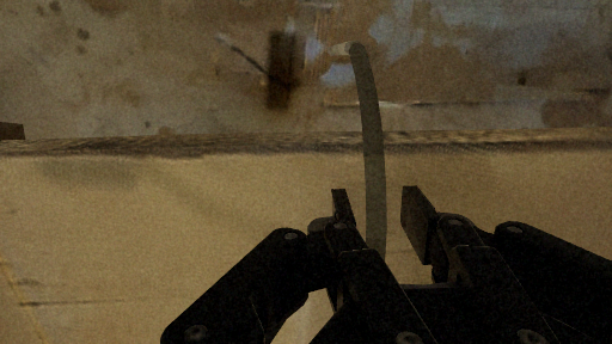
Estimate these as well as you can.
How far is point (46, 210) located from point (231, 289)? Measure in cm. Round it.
16 centimetres.
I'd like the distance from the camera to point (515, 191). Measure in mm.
179 millimetres.
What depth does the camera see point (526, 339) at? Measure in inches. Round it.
3 inches.
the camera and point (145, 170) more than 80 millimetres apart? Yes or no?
Yes.
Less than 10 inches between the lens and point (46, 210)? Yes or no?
Yes.
